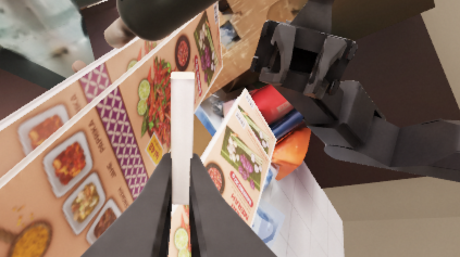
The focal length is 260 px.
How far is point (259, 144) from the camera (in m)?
0.480
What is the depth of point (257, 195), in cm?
41.8
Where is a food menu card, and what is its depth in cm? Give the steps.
Pixel: (261, 135)
Endpoints: (240, 95), (273, 150)
Size in pixels = sqrt((273 - 240)^2 + (150 - 95)^2) = 64 px
Actual size ≈ 13.2 cm
Distance = focal length * actual size / size in pixels = 260 * 13.2 / 64 = 53.6 cm
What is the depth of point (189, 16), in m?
0.150
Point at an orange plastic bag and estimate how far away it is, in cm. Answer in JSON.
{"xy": [283, 153], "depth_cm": 184.2}
